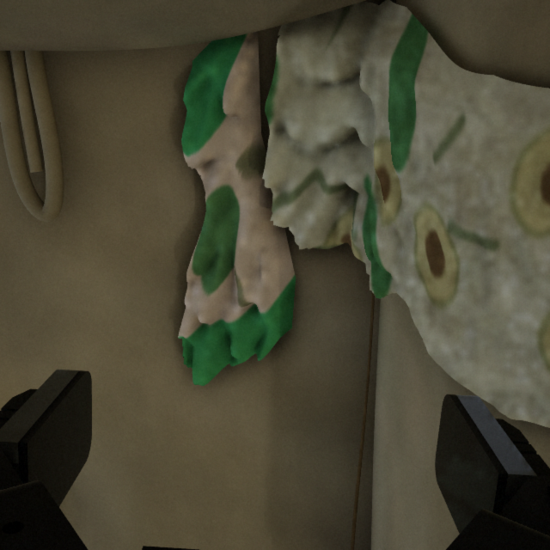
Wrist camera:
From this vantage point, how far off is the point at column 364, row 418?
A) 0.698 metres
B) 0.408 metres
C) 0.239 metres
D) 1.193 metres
B)
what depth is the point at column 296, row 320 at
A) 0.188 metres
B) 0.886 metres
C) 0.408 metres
C)
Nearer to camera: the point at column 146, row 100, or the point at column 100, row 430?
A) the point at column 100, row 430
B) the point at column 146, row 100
B)
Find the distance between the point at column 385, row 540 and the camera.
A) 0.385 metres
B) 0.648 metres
A)
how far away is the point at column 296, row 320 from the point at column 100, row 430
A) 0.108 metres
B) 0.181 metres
B)
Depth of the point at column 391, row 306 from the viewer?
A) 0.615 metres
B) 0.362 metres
B)
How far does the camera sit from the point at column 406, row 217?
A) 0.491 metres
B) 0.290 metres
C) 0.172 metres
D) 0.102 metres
B)
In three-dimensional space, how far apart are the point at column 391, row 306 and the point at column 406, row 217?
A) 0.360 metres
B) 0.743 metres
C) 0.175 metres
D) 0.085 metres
D)
